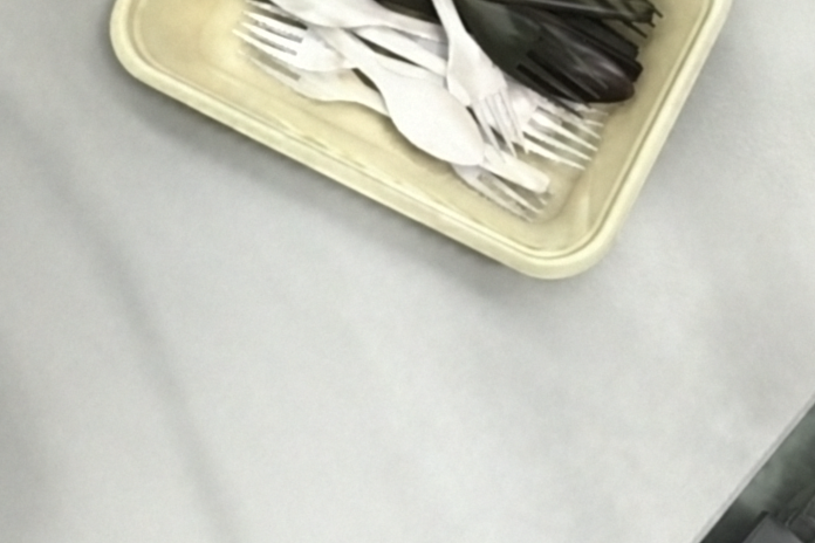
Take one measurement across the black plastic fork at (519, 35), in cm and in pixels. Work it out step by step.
Actual size ≈ 2.5 cm
Edge pixels: (497, 66), (533, 18)
Apparent size = √((533 - 497)² + (66 - 18)²) = 60 px
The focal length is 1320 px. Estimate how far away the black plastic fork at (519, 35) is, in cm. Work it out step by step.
Depth = focal length · actual size / apparent size = 1320 · 2.5 / 60 = 55.0 cm
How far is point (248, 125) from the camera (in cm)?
52.5
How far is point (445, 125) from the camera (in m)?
0.54
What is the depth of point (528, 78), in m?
0.54
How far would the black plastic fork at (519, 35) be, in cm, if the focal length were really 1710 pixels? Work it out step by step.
Depth = focal length · actual size / apparent size = 1710 · 2.5 / 60 = 71.2 cm
